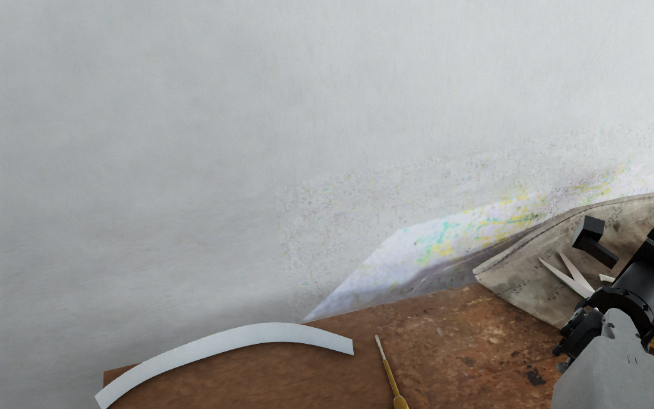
So how far is the yellow screwdriver at 402,404 from pixel 105,389?
Answer:
About 38.7 cm.
At what distance from the camera does the yellow screwdriver at 402,404 appear?
Answer:
About 78.3 cm.
Guess how far the white strip at 184,354 is from the lens.
Answer:
About 85.4 cm.
What's the length of the vector from the white strip at 184,354 to pixel 588,392?
Answer:
About 52.8 cm.
